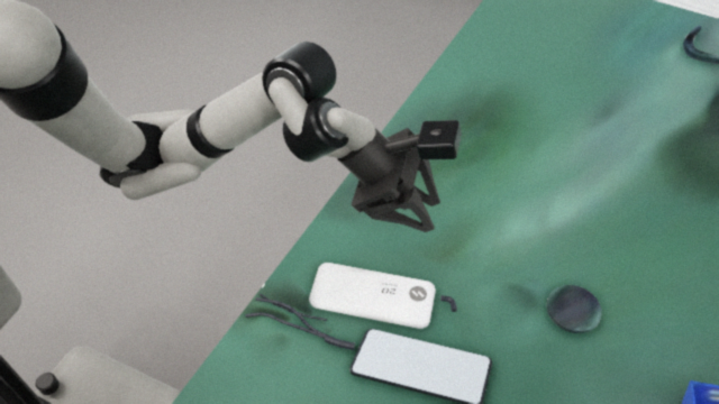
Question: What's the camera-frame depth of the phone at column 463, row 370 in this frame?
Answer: around 845 mm

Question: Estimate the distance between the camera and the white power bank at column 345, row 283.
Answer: around 918 mm

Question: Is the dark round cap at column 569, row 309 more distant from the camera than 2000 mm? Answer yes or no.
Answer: no

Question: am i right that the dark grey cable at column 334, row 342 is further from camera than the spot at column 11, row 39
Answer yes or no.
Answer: yes

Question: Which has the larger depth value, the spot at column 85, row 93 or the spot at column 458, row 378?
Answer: the spot at column 458, row 378

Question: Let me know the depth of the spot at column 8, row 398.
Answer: around 1104 mm

